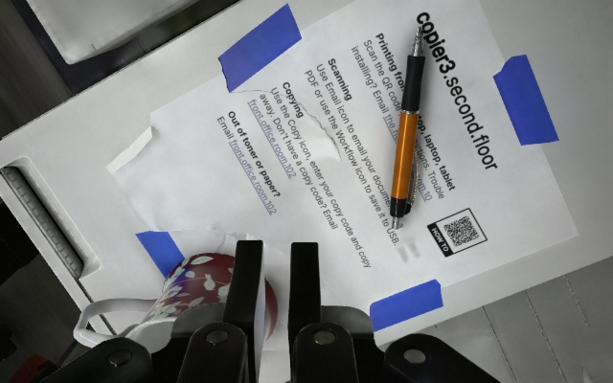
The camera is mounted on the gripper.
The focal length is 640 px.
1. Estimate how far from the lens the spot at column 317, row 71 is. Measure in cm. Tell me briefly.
Close to 43.0cm.
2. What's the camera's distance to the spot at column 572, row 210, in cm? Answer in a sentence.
Its depth is about 44.4cm.
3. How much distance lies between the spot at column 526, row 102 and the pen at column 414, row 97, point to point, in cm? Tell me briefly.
Around 7.5cm.
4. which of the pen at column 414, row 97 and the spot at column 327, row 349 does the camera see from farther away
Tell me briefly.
the pen at column 414, row 97
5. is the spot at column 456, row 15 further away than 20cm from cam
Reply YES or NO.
YES
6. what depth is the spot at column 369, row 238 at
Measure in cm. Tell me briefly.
46.9cm from the camera.
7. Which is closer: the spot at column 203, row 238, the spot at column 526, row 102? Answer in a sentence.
The spot at column 526, row 102 is nearer the lens.
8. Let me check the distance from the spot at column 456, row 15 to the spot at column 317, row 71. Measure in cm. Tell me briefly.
~9.6cm
